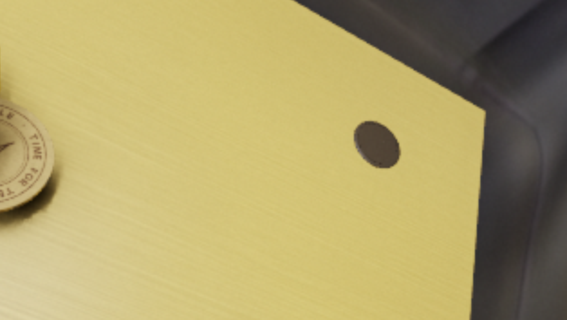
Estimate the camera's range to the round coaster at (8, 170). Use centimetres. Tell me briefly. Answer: I'd estimate 44.4 centimeters.
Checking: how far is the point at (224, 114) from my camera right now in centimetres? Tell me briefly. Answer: Somewhere near 59.3 centimeters.
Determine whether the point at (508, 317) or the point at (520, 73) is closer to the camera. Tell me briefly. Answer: Looks like the point at (508, 317).
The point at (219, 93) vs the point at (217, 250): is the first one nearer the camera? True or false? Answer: False
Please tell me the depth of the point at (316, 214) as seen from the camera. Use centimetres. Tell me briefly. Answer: It's 58.3 centimeters away.
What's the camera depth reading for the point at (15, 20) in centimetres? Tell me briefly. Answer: The depth is 54.7 centimeters.
